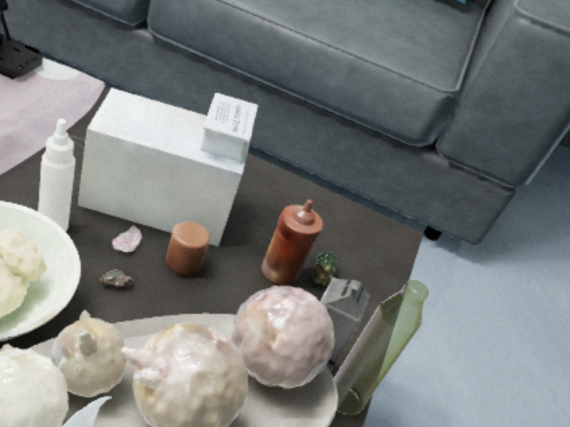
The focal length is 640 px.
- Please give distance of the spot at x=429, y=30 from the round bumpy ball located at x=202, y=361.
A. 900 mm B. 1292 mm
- B.
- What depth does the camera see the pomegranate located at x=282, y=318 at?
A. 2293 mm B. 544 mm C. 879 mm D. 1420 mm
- B.
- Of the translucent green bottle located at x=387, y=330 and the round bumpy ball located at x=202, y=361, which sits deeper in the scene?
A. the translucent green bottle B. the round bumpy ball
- A.
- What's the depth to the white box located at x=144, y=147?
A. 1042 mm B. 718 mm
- B.
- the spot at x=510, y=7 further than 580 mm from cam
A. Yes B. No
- A.
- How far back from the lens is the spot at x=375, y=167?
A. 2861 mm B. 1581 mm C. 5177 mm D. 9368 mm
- B.
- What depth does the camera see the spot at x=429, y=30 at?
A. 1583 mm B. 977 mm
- A.
